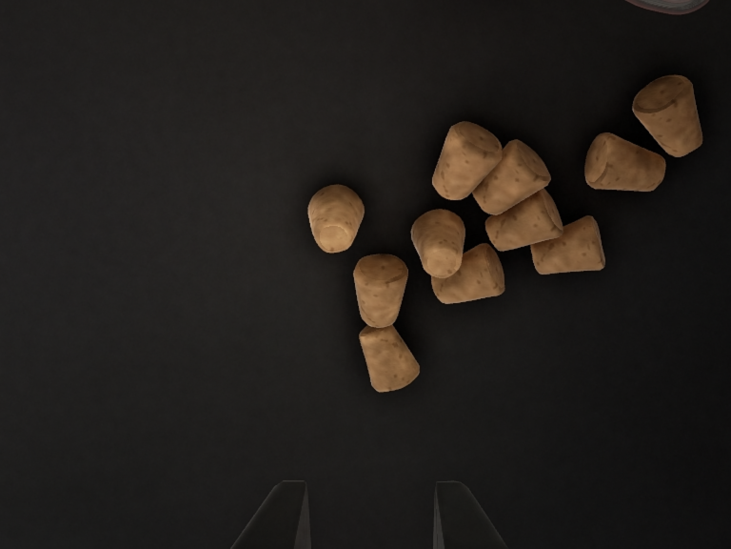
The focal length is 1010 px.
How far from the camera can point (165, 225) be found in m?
0.149

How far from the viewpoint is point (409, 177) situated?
14.5cm

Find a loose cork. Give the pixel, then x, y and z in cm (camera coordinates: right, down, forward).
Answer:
(387, 369), at (0.3, 1.4, 15.3)

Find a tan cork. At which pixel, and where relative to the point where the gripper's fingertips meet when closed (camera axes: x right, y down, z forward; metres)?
[332, 223], offset (-0.005, -0.034, 0.027)

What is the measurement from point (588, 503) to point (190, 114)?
0.094 metres

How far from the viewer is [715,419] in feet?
0.543

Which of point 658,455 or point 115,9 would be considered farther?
point 658,455

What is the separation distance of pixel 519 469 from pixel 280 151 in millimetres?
69

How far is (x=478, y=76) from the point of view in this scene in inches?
5.41

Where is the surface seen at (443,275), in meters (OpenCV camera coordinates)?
(0.011, 0.000, 0.141)

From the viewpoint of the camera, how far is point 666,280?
0.153 m

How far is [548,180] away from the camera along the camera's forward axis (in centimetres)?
13.9

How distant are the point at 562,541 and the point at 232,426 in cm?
6.2

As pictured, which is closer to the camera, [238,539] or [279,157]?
[238,539]

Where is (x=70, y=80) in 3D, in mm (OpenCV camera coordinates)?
(-40, -27, 138)

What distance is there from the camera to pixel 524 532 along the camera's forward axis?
0.583 ft

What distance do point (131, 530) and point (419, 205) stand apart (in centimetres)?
8.1

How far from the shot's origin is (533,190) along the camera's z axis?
13.9 cm

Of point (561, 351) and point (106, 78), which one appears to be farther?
point (561, 351)
